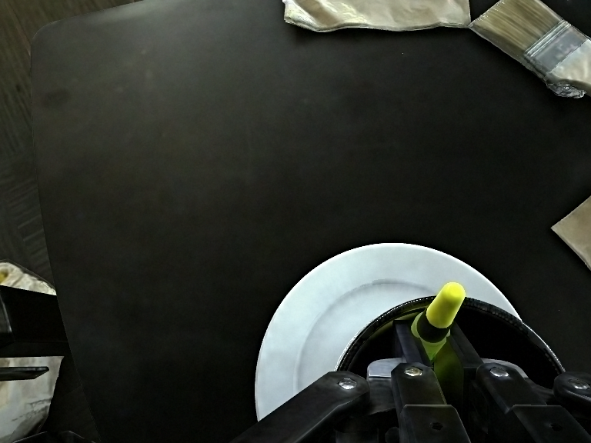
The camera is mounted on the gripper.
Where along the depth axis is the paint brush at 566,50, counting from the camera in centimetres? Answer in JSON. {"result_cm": 34.2}
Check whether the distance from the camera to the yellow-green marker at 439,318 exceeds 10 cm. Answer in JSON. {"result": true}
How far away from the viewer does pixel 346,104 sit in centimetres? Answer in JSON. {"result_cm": 36.2}
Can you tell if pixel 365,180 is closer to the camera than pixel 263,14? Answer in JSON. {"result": true}
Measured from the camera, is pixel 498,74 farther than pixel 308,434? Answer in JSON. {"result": true}
